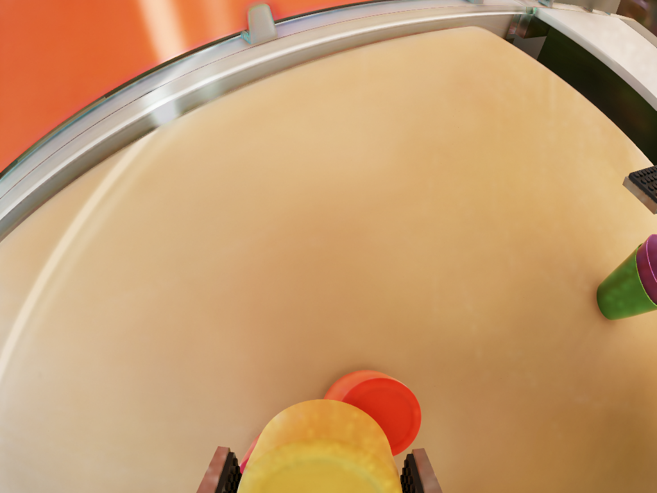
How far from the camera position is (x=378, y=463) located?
78 mm

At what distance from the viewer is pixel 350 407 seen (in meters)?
0.151

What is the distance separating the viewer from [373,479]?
0.243 ft

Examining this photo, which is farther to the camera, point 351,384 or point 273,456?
point 351,384

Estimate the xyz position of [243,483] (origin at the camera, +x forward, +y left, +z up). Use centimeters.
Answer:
(7.4, 2.6, -7.2)

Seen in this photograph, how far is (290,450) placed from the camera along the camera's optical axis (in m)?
0.079

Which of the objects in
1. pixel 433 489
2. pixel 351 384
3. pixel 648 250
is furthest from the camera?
pixel 648 250

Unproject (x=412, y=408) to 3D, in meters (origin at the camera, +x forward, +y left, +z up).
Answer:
(0.169, -0.051, -0.099)

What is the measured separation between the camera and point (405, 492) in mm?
84

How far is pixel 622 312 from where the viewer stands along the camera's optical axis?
0.238 m

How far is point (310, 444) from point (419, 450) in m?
0.041

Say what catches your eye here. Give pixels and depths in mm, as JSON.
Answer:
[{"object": "green plastic cup", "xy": [627, 289], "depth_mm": 222}]

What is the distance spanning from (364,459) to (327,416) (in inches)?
1.51

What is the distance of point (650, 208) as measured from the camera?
0.262ft

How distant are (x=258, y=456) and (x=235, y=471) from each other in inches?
0.80

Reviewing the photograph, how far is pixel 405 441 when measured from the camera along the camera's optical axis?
15.9 cm

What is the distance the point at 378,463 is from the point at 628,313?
0.355 m

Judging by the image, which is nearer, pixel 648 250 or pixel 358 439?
pixel 358 439
